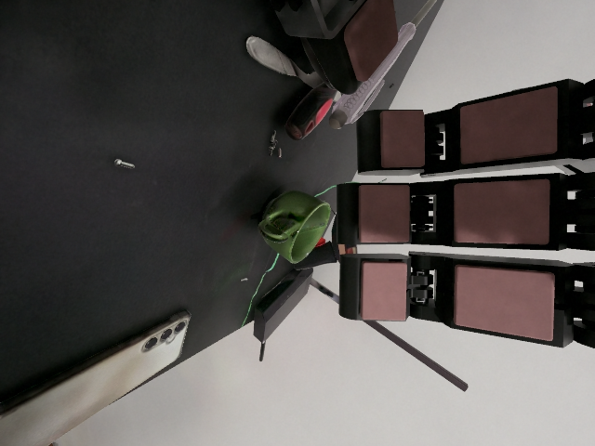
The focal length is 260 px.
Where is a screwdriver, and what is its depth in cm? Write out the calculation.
Location: (304, 112)
Edge pixels: (299, 102), (321, 120)
Span in the image = √((321 - 299)² + (120 - 102)²) = 28 px
True span ≈ 3.2 cm
Depth = focal length · true span / span in the image = 260 · 3.2 / 28 = 29.7 cm
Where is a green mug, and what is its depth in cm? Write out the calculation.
Location: (283, 215)
Edge pixels: (275, 249), (311, 195)
Span in the image = √((311 - 275)² + (249 - 195)²) = 65 px
True span ≈ 8.8 cm
Depth = focal length · true span / span in the image = 260 · 8.8 / 65 = 35.2 cm
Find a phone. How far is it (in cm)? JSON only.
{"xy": [84, 384], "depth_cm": 23.7}
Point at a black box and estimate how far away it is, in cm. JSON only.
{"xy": [275, 304], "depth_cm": 52.8}
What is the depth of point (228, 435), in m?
0.84
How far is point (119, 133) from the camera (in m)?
0.17
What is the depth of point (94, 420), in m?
1.21
